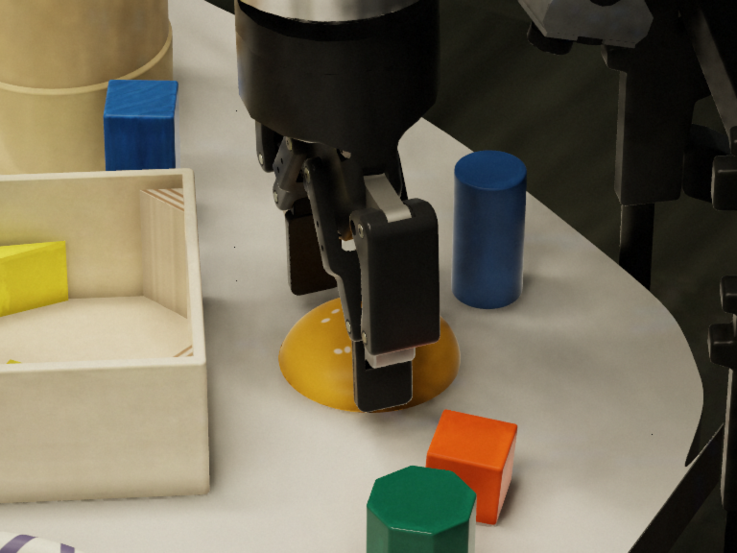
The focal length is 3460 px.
Q: Does the surface at <81, 88> sit beyond the 10 feet mark from the camera? Format: JSON
A: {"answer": false}
Q: Can you estimate how far the surface at <402, 212> is from the blue cylinder block @ <477, 265> (feet)? Format: JSON
A: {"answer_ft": 0.4}
Q: Need depth of the surface at <439, 546> from the camera. Measure in feet. Format: JSON
A: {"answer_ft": 4.0}
Q: please estimate depth for the blue cylinder block @ <477, 265>
Measure in feet. Format: JSON
A: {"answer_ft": 4.5}
